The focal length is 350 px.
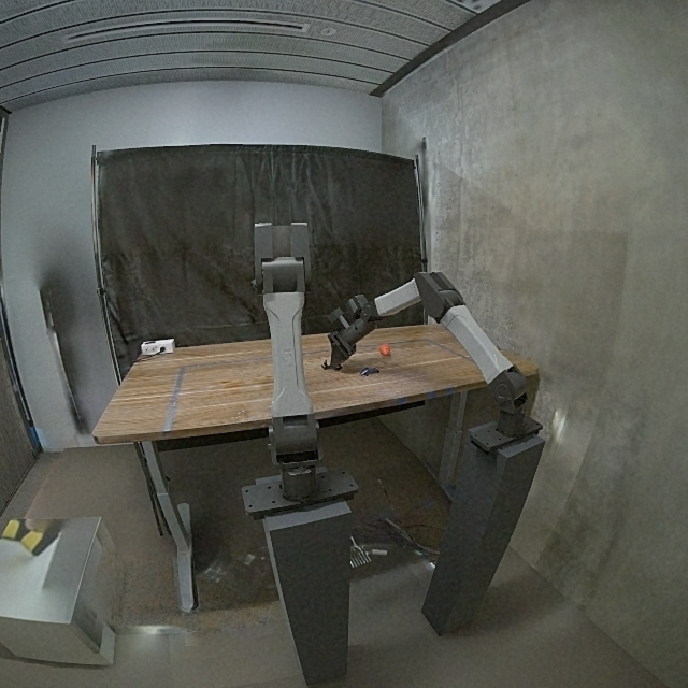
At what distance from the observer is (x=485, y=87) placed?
118.6cm

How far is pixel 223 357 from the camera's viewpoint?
1278 mm

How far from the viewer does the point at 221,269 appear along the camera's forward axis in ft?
4.474

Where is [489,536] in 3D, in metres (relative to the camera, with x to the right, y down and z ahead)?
(0.377, 0.499, 0.742)

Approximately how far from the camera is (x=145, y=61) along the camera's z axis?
4.031 ft

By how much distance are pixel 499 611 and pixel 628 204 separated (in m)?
1.514

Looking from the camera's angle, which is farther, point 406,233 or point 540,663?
point 406,233

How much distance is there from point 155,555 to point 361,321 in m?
1.391

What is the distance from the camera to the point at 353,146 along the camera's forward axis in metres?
2.104

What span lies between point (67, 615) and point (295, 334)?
1.132 m

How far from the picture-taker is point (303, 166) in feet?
4.573

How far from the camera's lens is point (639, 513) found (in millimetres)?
732

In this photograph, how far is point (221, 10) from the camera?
0.948 m

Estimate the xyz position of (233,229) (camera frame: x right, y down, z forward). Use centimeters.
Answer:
(-46.7, -48.6, 136.0)

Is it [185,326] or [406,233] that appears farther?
[406,233]

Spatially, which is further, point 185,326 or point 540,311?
point 185,326

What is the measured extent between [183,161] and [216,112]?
0.916m
